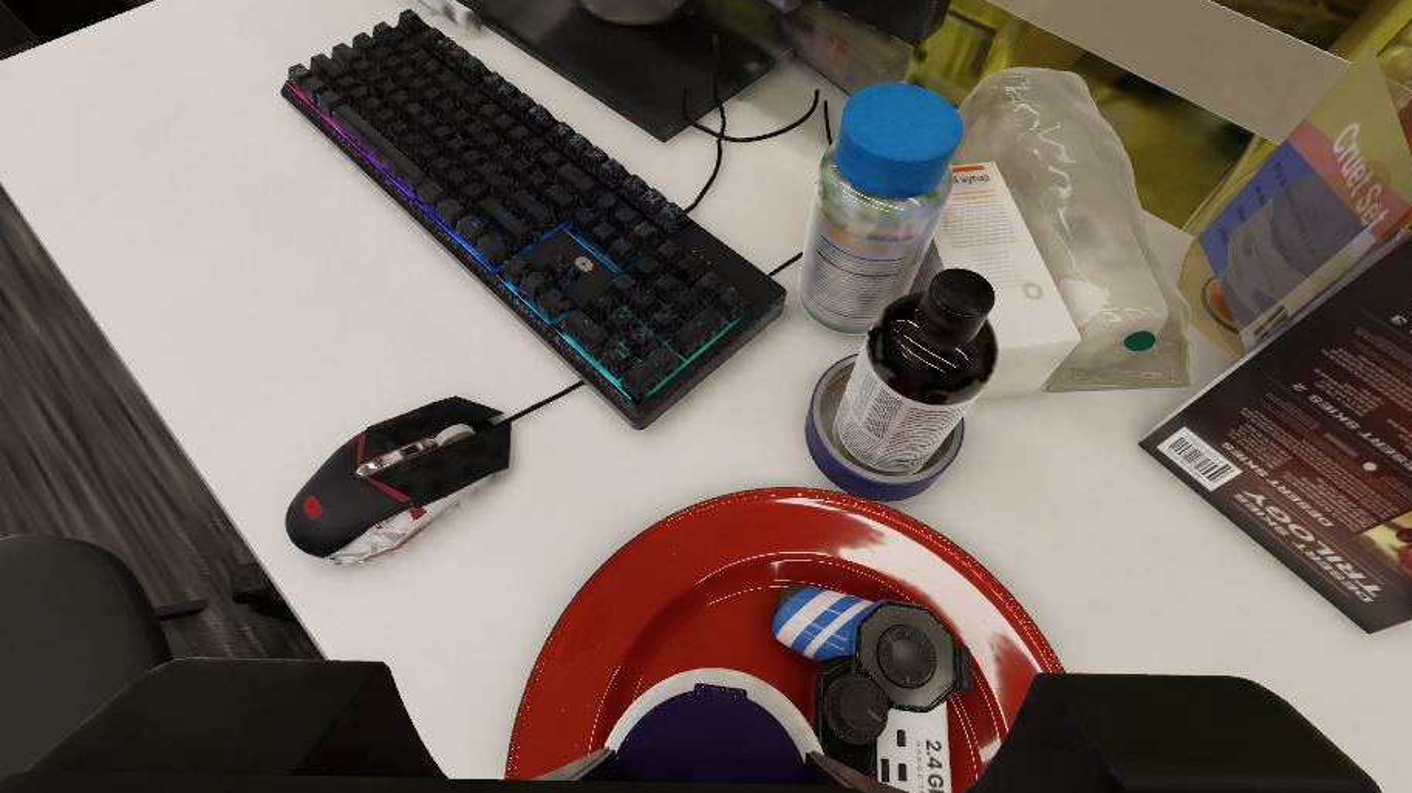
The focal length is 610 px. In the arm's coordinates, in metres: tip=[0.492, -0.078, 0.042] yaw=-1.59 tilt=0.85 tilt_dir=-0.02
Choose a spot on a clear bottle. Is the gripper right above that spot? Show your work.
Clear bottle: at (888, 245)
Where the gripper would land: (706, 762)
Gap right in the picture ~ 0.092 m
Gap up in the picture ~ 0.240 m
Picture right, in the arm's axes = (cos(yaw), sin(yaw)) = (cos(-1.59), sin(-1.59)) = (-0.019, -1.000)
Picture up, in the arm's axes = (-sin(yaw), cos(yaw)) = (1.000, -0.019)
Move = gap right * picture right + gap up * picture up = 0.092 * (-0.019, -1.000) + 0.240 * (1.000, -0.019) = (0.238, -0.097) m
Target = tip + move = (0.492, -0.078) + (0.238, -0.097) = (0.730, -0.175) m
Length of the move = sqrt(0.238**2 + (-0.097)**2) = 0.257 m
Lined up (within 0.02 m)? 0.257 >= 0.02, so no
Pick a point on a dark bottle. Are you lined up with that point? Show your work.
Dark bottle: at (902, 373)
Where the gripper would land: (706, 762)
Gap right in the picture ~ 0.082 m
Gap up in the picture ~ 0.148 m
Picture right, in the arm's axes = (cos(yaw), sin(yaw)) = (cos(-1.59), sin(-1.59)) = (-0.019, -1.000)
Picture up, in the arm's axes = (-sin(yaw), cos(yaw)) = (1.000, -0.019)
Move = gap right * picture right + gap up * picture up = 0.082 * (-0.019, -1.000) + 0.148 * (1.000, -0.019) = (0.146, -0.085) m
Target = tip + move = (0.492, -0.078) + (0.146, -0.085) = (0.638, -0.163) m
Length of the move = sqrt(0.146**2 + (-0.085)**2) = 0.169 m
Lined up (within 0.02 m)? 0.169 >= 0.02, so no
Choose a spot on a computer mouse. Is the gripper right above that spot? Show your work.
Computer mouse: at (392, 490)
Where the gripper would land: (706, 762)
Gap right in the picture ~ -0.165 m
Gap up in the picture ~ 0.117 m
Picture right, in the arm's axes = (cos(yaw), sin(yaw)) = (cos(-1.59), sin(-1.59)) = (-0.019, -1.000)
Picture up, in the arm's axes = (-sin(yaw), cos(yaw)) = (1.000, -0.019)
Move = gap right * picture right + gap up * picture up = -0.165 * (-0.019, -1.000) + 0.117 * (1.000, -0.019) = (0.120, 0.163) m
Target = tip + move = (0.492, -0.078) + (0.120, 0.163) = (0.612, 0.085) m
Length of the move = sqrt(0.120**2 + 0.163**2) = 0.202 m
Lined up (within 0.02 m)? 0.202 >= 0.02, so no
